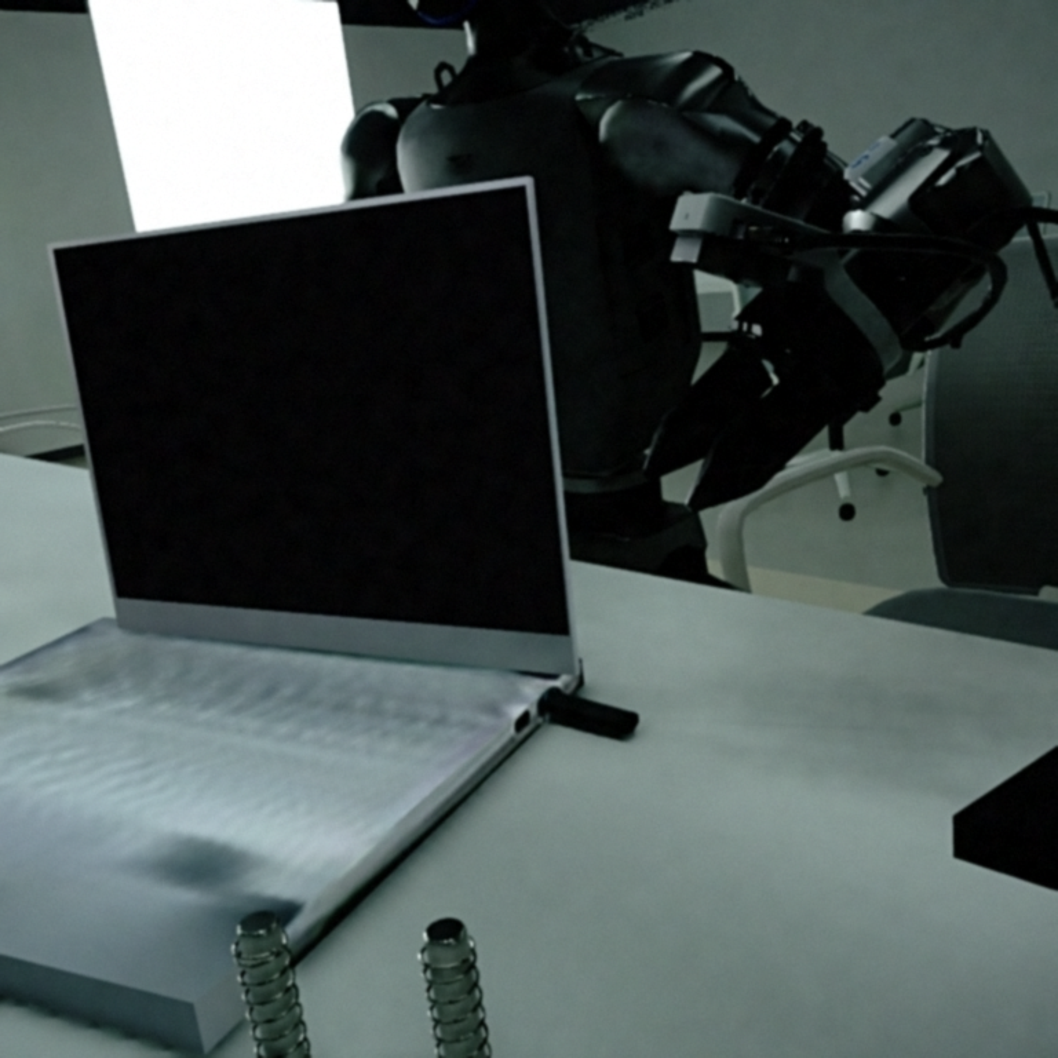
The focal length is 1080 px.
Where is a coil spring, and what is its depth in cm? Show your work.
Location: (261, 1022)
Endpoints: (245, 1004), (298, 992)
Apparent size = √((298 - 245)² + (1004 - 992)²) = 54 px
True size ≈ 1.6 cm
Distance from the camera = focal length × true size / apparent size = 1080 × 1.6 / 54 = 32.0 cm
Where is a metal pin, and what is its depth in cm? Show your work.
Location: (453, 933)
Endpoints: (442, 919), (450, 964)
Apparent size = √((450 - 442)² + (964 - 919)²) = 46 px
True size ≈ 1.2 cm
Distance from the camera = focal length × true size / apparent size = 1080 × 1.2 / 46 = 28.2 cm
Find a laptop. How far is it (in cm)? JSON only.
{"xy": [289, 492], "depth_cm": 61.8}
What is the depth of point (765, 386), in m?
0.523
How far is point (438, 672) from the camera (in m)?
0.584
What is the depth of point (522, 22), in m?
0.746
